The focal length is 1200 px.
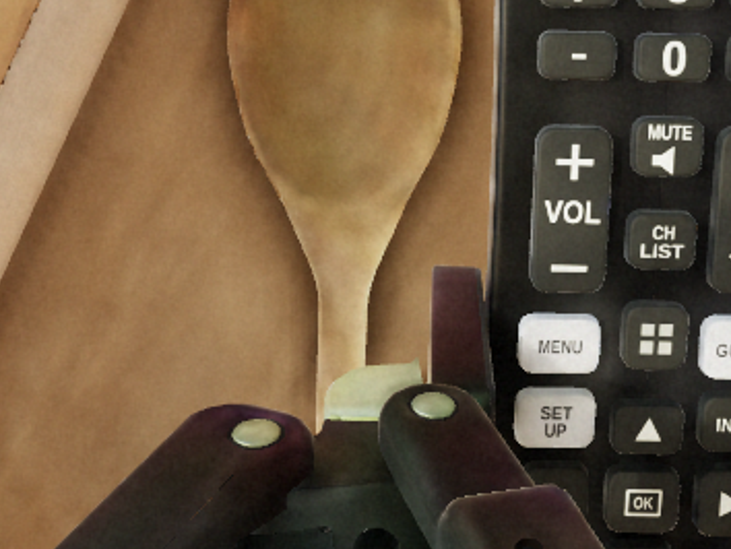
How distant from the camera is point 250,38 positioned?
0.280 m

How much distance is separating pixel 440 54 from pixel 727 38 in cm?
14.6

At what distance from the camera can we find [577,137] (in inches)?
5.78

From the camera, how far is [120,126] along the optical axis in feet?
0.964

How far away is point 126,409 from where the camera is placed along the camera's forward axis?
1.012 ft

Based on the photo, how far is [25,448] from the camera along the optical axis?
0.307 m

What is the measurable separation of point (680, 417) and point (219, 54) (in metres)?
0.174

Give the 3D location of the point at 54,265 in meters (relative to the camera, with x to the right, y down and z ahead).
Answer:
(-0.076, -0.002, 0.299)

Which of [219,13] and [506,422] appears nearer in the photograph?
[506,422]

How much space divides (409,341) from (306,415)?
1.30 inches

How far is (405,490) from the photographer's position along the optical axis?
11.7 cm

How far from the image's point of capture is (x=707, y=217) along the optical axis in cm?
15.1

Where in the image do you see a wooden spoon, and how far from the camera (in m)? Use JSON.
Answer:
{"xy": [383, 5], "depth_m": 0.287}

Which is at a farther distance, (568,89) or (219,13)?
(219,13)

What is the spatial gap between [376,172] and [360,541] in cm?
17.2

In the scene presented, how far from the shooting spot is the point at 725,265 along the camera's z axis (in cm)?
15.0

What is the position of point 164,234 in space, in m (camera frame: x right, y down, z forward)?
(-0.050, -0.010, 0.300)
